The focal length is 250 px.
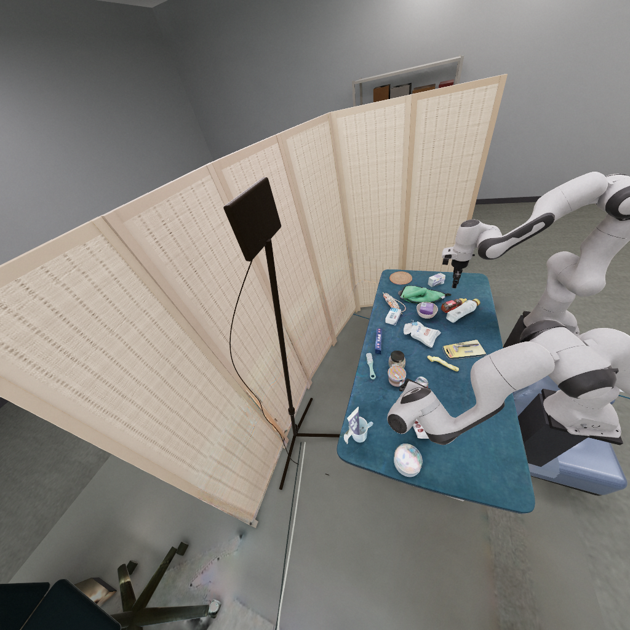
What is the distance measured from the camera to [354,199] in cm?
190.3

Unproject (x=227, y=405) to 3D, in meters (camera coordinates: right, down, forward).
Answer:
(-0.435, 0.451, 1.220)

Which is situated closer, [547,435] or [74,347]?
[74,347]

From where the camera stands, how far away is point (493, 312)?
144.7cm

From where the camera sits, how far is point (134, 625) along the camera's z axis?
1207 mm

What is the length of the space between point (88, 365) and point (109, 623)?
121.4 cm

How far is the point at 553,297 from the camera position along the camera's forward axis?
45.61 inches

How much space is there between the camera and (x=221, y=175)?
1.046m

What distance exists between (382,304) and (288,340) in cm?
69.3

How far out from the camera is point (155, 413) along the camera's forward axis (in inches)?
34.70

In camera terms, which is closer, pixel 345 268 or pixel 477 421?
pixel 477 421

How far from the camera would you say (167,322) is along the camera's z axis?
900mm

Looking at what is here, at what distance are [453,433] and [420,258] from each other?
1.779m

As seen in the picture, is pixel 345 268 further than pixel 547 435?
Yes

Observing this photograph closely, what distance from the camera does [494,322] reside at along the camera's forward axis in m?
1.393

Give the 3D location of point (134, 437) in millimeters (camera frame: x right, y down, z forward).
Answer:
(-601, 407, 818)

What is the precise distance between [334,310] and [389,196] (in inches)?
40.15

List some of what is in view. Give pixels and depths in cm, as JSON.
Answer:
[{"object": "chair", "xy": [84, 615], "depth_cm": 104.7}, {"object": "light stand", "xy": [254, 218], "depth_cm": 70.0}, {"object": "razor", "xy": [462, 347], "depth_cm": 130.1}]
